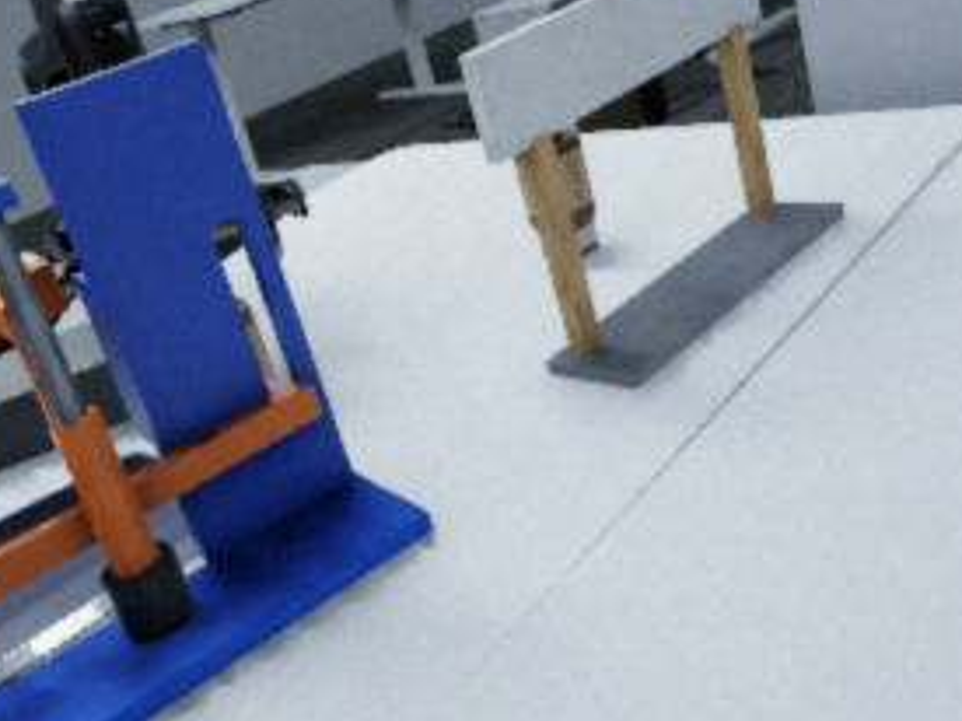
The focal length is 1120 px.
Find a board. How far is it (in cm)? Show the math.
Position in the image: (697, 8)
Endpoints: (580, 0), (720, 317)
Size in the image = sqrt((720 - 580)^2 + (317 - 0)^2) = 347 px
True size ≈ 18.4 cm
Depth = focal length * true size / size in the image = 1120 * 18.4 / 347 = 59.4 cm
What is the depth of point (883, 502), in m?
0.425
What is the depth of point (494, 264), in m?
0.785
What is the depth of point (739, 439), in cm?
49.3
